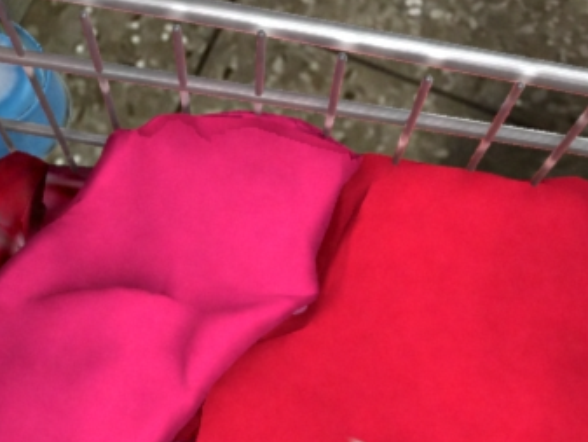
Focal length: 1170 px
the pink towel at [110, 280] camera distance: 399mm
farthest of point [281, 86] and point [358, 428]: Point [281, 86]
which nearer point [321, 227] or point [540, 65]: Point [540, 65]
